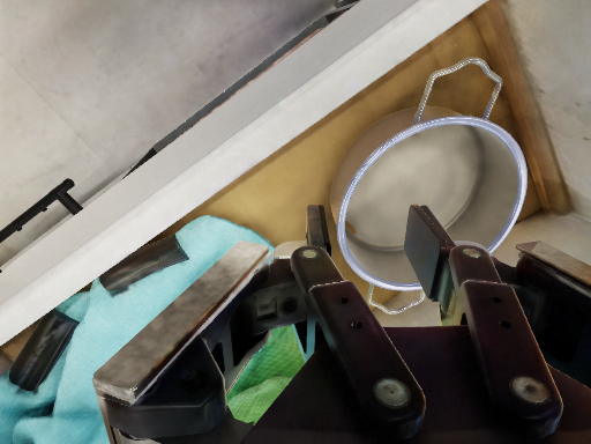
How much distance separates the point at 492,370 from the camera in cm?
8.1

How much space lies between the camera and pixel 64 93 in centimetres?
64.5

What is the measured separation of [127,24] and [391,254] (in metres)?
0.567

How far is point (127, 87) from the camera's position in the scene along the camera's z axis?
0.649 meters

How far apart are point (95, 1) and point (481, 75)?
1.964ft

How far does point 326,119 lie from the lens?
0.208 m

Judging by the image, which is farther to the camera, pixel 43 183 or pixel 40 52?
pixel 43 183

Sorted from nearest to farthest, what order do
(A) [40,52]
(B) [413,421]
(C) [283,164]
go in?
(B) [413,421] → (C) [283,164] → (A) [40,52]

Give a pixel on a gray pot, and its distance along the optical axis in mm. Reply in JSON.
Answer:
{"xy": [369, 182], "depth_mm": 227}

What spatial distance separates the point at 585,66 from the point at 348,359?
0.151m

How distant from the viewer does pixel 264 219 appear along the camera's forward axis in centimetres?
22.7

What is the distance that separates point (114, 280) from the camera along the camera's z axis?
0.221 metres

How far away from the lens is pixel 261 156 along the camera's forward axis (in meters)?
0.142

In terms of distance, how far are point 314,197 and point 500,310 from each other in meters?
0.140

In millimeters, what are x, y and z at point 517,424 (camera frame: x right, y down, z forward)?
(39, 36, 73)

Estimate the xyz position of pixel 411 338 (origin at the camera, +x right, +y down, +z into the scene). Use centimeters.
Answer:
(2.7, 2.7, 9.8)

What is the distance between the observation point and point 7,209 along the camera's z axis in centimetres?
71.0

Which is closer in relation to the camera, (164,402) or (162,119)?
(164,402)
